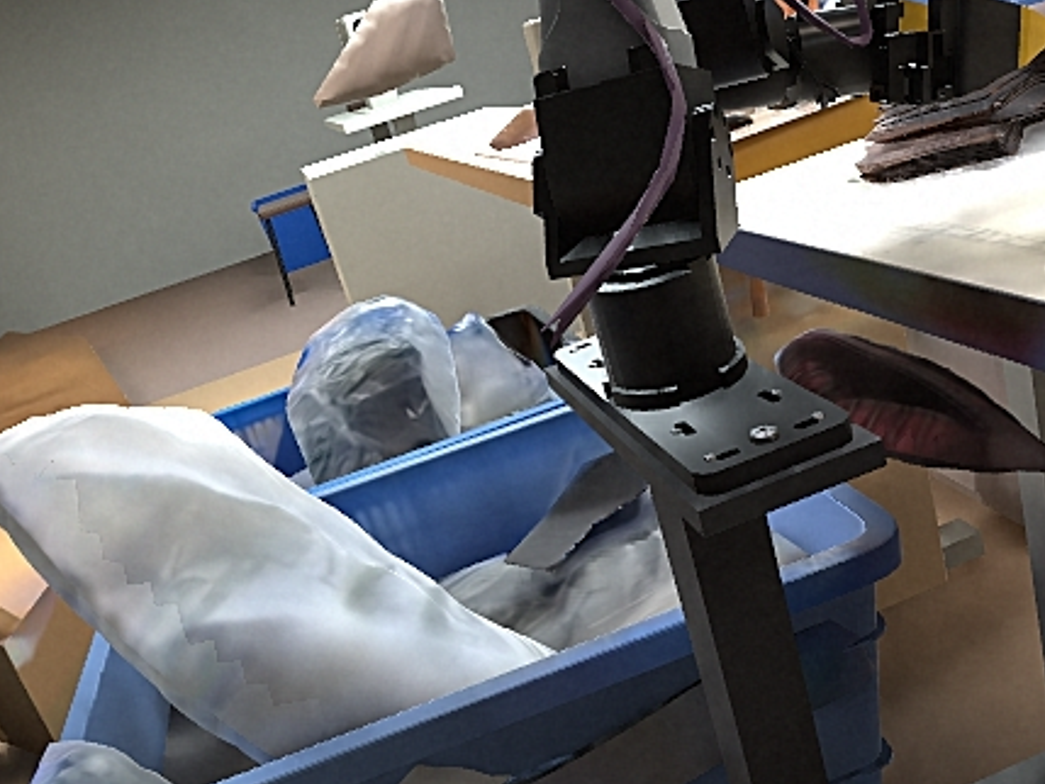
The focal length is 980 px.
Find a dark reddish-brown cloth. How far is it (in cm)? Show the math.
Position in the image: (875, 398)
Edge pixels: (898, 459), (952, 372)
Apparent span = √((952 − 898)² + (459 − 372)²) = 102 px
Real span ≈ 6.4 cm
Distance = focal length × real span / apparent span = 980 × 6.4 / 102 = 61.5 cm
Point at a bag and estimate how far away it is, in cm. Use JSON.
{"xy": [91, 780], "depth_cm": 62.0}
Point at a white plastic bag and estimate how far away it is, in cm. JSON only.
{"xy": [230, 600], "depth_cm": 64.2}
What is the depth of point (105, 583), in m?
0.635
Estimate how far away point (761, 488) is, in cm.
37.8
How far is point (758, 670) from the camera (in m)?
0.504
